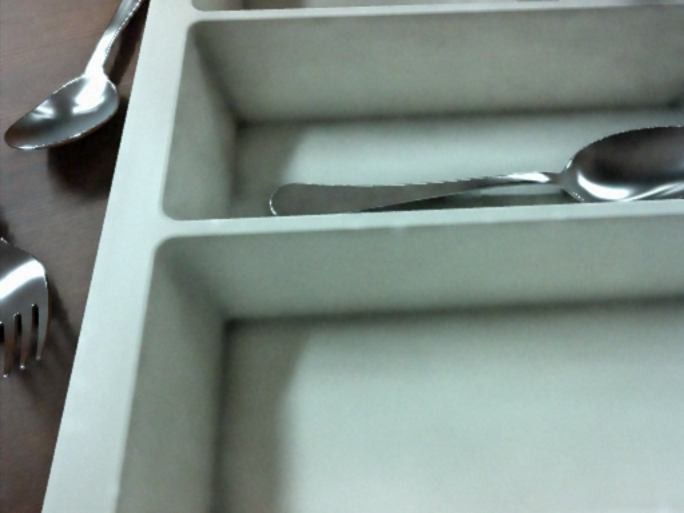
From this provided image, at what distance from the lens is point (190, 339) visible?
15.4 centimetres

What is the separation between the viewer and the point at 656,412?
0.545 ft

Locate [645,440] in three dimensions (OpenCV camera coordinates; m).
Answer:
(0.105, 0.064, 0.162)

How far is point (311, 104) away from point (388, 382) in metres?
0.133

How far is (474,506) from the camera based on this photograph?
0.501 feet

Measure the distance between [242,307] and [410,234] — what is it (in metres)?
0.071

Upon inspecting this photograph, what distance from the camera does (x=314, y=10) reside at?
7.59 inches

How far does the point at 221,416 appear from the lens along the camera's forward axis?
0.165 metres

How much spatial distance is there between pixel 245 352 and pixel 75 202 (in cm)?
10.8

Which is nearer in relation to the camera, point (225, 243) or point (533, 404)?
point (225, 243)

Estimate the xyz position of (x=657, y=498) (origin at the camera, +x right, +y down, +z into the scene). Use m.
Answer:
(0.104, 0.080, 0.154)

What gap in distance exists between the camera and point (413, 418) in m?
0.166

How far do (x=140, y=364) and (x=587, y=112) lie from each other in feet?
0.749

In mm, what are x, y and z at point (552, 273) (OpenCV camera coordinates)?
(76, 6, 170)

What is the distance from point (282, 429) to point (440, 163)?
13.5cm

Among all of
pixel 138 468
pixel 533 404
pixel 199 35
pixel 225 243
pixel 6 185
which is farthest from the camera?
pixel 6 185

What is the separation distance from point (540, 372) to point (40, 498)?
17.9cm

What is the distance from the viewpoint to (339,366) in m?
0.174

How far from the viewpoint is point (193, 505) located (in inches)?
5.58

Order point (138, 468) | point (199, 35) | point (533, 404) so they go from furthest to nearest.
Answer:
point (199, 35)
point (533, 404)
point (138, 468)

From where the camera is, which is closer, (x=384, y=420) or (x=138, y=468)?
(x=138, y=468)

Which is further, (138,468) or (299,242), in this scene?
(299,242)

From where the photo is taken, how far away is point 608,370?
17.3 centimetres
